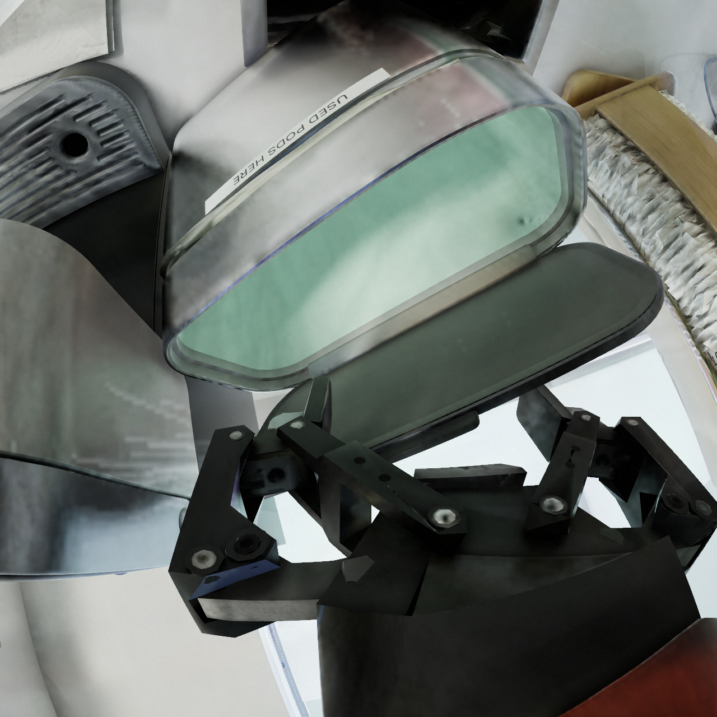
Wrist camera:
> Tell me the distance from the camera to the spot at pixel (329,386).
145 mm.
> From where the camera is, is the drip tray at (124,81) the more distant one compared to the wooden cup dispenser at (680,141)?
No.
> What distance is the container at (396,144) from the camera at?
120 mm.
> What distance is the spot at pixel (537,530) from the camera at?
69 mm.
> What's the depth to the spot at pixel (52,119)?
164 mm.
> Work out how far the spot at pixel (406,267) is from the container at (396,144).
117 mm.
